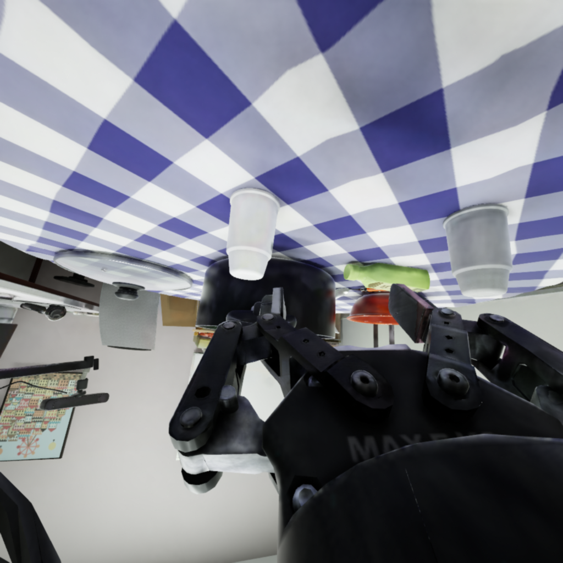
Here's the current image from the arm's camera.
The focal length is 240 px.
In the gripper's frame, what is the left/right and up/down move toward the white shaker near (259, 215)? 5.6 cm to the left, then 4.8 cm up
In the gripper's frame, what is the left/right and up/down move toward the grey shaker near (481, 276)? 11.9 cm to the right, then 0.5 cm up
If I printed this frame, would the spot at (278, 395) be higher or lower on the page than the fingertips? lower
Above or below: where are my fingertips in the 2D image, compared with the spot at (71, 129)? below
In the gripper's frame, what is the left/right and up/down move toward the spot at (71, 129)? 17.4 cm to the left, then 10.5 cm up
